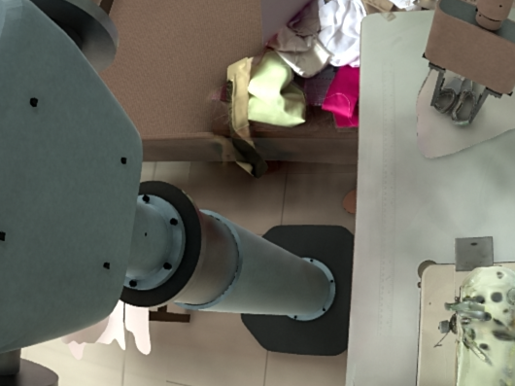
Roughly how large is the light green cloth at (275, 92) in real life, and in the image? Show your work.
True size: about 22.4 cm
Opposite edges: (274, 49), (277, 126)
Apparent size = sqrt((277 - 274)^2 + (126 - 49)^2) = 77 px
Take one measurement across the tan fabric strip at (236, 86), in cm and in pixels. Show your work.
True size: about 21.2 cm
Opposite edges: (236, 62), (238, 129)
Apparent size = sqrt((238 - 236)^2 + (129 - 62)^2) = 67 px
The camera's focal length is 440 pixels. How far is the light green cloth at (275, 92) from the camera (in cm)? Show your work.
Distance = focal length * true size / apparent size = 440 * 22.4 / 77 = 128.0 cm
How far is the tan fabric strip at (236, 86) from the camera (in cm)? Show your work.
Distance = focal length * true size / apparent size = 440 * 21.2 / 67 = 139.2 cm
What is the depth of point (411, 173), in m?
0.74
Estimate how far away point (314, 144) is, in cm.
135.2
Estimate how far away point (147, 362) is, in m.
1.48
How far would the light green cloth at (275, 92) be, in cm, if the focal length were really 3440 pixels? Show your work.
Distance = focal length * true size / apparent size = 3440 * 22.4 / 77 = 1000.7 cm
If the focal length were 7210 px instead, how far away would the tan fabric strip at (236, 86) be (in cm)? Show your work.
Distance = focal length * true size / apparent size = 7210 * 21.2 / 67 = 2281.4 cm
